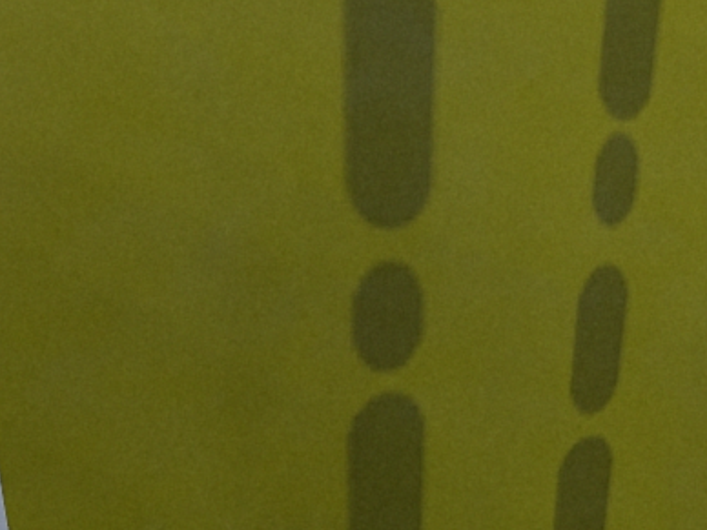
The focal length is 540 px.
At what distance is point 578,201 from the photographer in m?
0.027

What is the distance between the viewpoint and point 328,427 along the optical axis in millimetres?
26

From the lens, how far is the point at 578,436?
0.098 ft

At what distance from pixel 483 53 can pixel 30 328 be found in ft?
0.070

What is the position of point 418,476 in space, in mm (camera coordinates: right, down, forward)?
(3, 11, 27)

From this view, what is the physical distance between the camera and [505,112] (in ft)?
0.081

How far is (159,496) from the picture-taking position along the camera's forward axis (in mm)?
24

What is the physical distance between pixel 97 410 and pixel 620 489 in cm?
2.9

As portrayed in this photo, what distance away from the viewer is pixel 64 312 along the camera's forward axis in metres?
0.022

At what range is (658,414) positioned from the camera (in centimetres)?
3.1

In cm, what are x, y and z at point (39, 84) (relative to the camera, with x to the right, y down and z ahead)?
(-1.1, -0.6, 2.1)

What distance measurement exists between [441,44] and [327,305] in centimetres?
1.3

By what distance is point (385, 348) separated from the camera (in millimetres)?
26

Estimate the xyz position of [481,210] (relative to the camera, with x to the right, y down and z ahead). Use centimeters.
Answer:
(0.6, -0.3, 2.5)

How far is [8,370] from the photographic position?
22 mm
